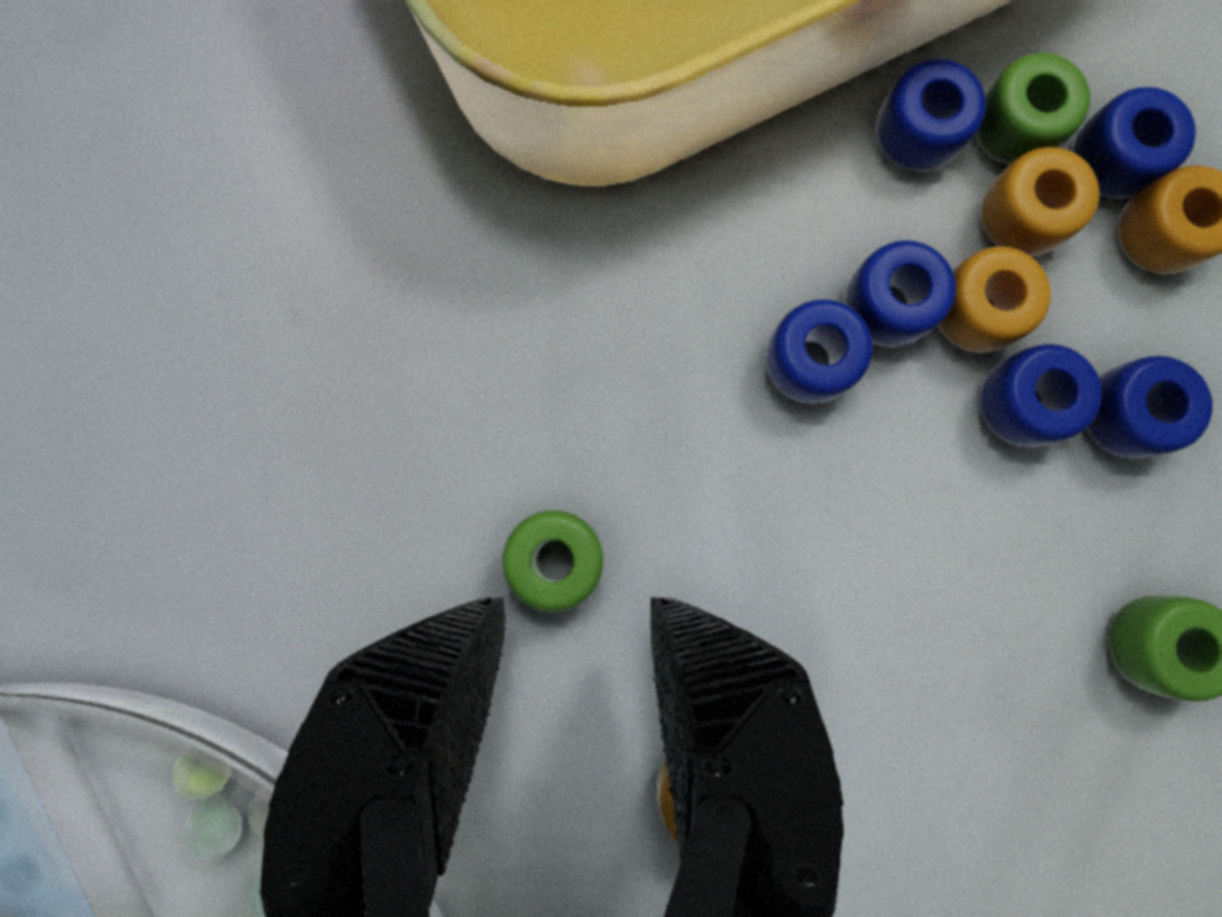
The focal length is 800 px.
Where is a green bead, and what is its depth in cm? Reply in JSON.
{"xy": [1189, 637], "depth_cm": 22.4}
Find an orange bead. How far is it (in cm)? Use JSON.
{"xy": [1055, 190], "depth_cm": 23.6}
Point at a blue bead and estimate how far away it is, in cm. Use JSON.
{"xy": [786, 371], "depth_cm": 22.3}
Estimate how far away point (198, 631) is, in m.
0.232
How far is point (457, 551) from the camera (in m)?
0.235
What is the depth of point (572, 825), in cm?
22.6
